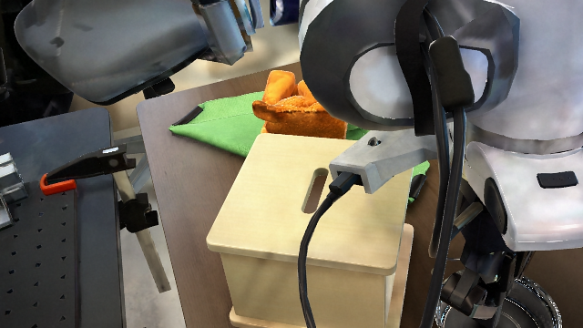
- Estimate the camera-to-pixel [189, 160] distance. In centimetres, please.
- 73.0 cm
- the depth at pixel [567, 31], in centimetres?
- 28.8 cm
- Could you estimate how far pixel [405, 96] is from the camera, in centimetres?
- 30.1 cm
